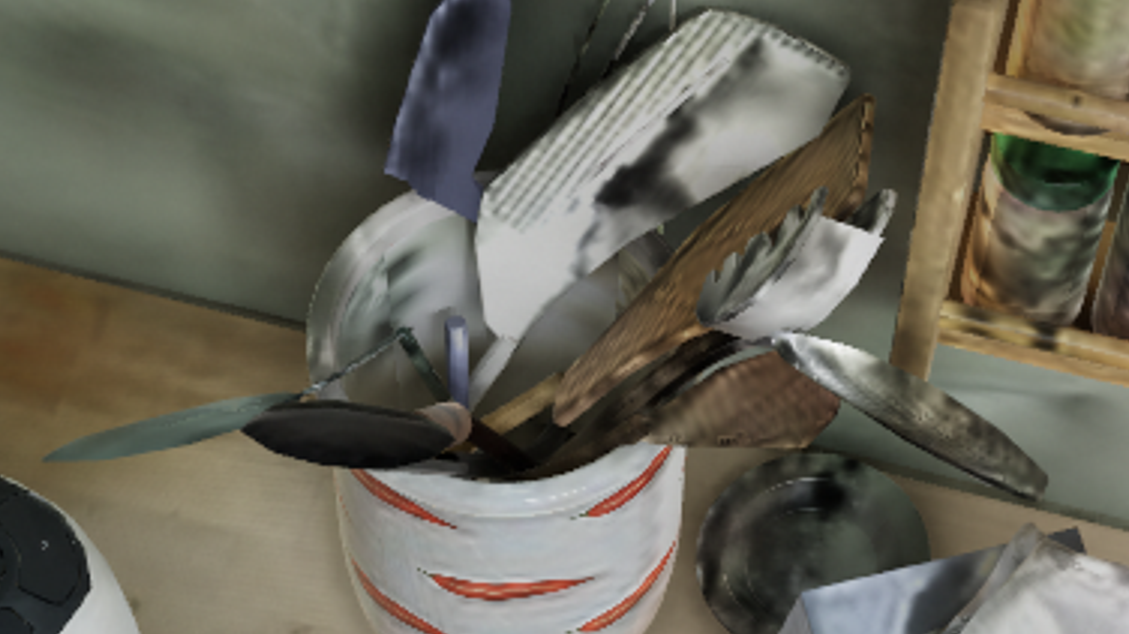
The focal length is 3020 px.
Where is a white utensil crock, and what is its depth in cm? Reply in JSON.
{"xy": [553, 548], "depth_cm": 109.5}
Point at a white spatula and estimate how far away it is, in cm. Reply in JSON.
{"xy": [593, 196], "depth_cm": 109.9}
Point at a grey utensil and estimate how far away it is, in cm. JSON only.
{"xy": [199, 416], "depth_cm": 102.3}
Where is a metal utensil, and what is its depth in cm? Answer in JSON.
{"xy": [974, 434], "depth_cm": 96.6}
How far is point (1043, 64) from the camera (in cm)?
91.6
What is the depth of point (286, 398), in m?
1.036
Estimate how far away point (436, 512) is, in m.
1.075
